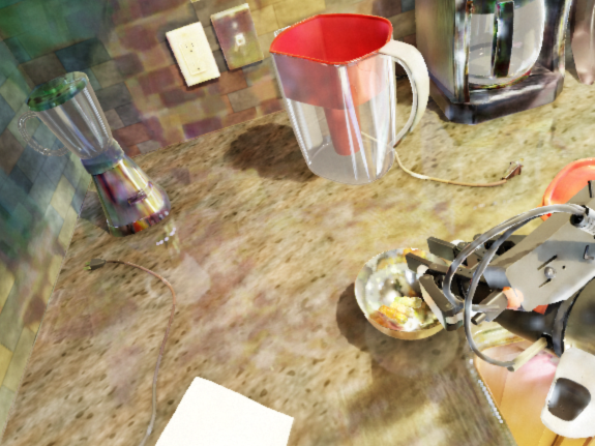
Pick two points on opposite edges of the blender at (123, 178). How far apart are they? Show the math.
Real span ≈ 17.0 cm
Opposite edges: (110, 146), (144, 228)
Span in the image = √((144 − 110)² + (228 − 146)²) = 89 px
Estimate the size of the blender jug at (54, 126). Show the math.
Real span ≈ 14.4 cm
Opposite edges: (23, 140), (100, 106)
Span in the image = √((100 − 23)² + (140 − 106)²) = 84 px
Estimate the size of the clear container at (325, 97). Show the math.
Real span ≈ 27.7 cm
Opposite edges: (331, 13), (384, 174)
Span in the image = √((384 − 331)² + (174 − 13)²) = 169 px
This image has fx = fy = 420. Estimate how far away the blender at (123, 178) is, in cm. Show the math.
Depth = focal length × real span / span in the image = 420 × 17.0 / 89 = 80.2 cm
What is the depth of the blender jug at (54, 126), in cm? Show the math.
Depth = focal length × real span / span in the image = 420 × 14.4 / 84 = 72.0 cm
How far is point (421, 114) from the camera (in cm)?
61.2
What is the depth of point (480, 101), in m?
0.746
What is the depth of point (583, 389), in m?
0.301
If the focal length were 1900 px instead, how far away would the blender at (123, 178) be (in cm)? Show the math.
Depth = focal length × real span / span in the image = 1900 × 17.0 / 89 = 362.9 cm
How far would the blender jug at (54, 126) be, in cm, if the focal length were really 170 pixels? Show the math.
Depth = focal length × real span / span in the image = 170 × 14.4 / 84 = 29.1 cm
